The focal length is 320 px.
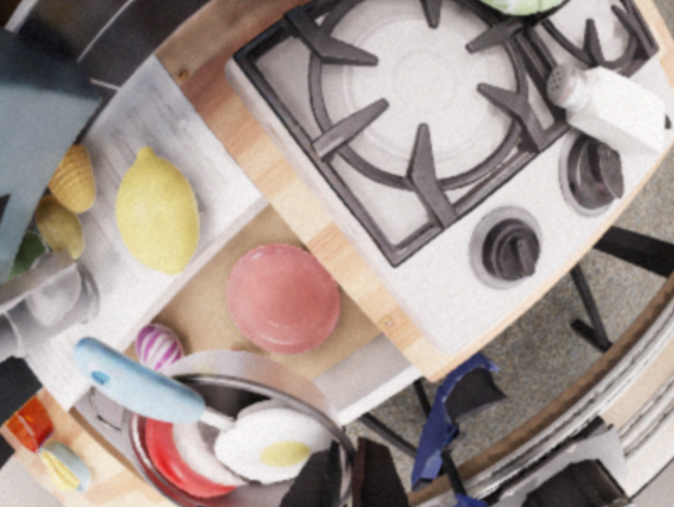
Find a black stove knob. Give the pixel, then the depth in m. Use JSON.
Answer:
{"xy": [507, 246], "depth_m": 0.144}

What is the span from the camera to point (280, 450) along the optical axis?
0.353ft

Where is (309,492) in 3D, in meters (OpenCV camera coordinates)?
(-0.011, 0.076, 0.081)

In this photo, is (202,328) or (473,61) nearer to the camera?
(473,61)

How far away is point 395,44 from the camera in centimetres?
12.8

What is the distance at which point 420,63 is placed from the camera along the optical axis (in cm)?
12.8

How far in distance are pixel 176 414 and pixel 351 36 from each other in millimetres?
174

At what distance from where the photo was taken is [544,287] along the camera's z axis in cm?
17.9

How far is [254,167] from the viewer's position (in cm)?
16.1

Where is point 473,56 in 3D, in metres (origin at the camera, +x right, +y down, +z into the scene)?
(0.068, -0.100, 0.128)

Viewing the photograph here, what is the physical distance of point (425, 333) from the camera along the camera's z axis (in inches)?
6.91

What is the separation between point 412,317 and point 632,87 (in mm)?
182

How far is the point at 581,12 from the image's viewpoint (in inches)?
4.42

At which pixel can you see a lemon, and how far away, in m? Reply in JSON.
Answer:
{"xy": [163, 217], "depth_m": 0.127}

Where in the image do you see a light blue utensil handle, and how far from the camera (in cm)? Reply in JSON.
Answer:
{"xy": [141, 390], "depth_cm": 6.6}

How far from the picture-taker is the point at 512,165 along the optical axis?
5.45 inches

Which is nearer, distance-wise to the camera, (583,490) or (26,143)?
(26,143)

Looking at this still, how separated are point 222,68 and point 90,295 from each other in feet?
0.566

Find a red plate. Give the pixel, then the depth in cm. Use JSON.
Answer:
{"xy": [305, 295], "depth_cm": 26.3}

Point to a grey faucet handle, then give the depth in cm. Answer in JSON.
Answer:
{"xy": [56, 287], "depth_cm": 12.5}

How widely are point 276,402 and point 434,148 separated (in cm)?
13.2

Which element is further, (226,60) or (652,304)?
(652,304)

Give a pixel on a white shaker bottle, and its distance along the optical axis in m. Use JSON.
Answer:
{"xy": [624, 111], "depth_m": 0.098}
